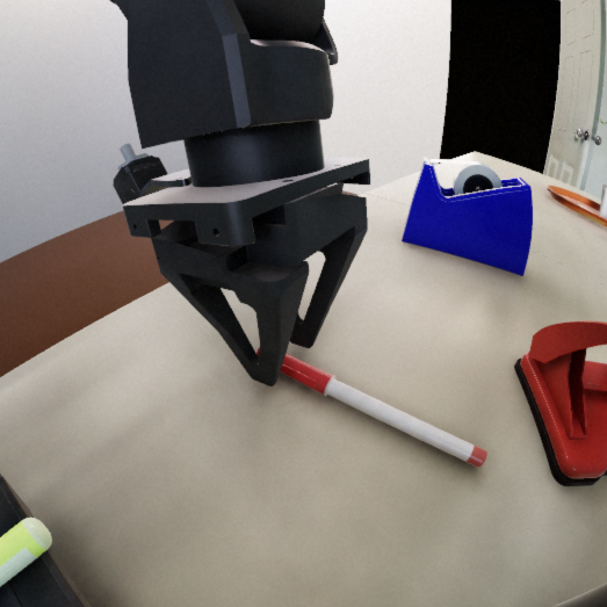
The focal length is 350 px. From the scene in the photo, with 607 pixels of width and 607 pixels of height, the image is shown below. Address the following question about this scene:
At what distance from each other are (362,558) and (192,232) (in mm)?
149

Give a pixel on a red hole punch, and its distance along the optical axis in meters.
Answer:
(583, 438), 0.137 meters

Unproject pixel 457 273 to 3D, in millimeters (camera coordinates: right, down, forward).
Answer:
(147, -29, 309)

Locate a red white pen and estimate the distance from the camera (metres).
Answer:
(334,390), 0.171 metres

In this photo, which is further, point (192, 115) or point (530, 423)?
point (530, 423)

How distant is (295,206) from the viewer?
110mm

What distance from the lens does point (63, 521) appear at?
0.100m

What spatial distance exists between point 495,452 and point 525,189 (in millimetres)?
252

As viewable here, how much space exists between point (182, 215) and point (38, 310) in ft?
5.935

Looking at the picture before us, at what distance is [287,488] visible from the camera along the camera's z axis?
13.2cm

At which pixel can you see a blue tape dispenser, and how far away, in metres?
(498,216), 0.302 metres

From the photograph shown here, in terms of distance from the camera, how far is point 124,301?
1.498m

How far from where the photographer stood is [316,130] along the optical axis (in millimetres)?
123

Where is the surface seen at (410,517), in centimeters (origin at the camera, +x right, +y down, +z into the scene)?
(4.8, 8.8, 12.3)

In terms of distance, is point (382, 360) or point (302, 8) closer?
point (302, 8)

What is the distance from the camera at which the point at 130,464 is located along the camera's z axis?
131 millimetres

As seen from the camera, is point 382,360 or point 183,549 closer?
point 183,549

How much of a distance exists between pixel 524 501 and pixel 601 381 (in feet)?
0.390

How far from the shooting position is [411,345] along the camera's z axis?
218 millimetres

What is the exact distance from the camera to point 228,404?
0.168m
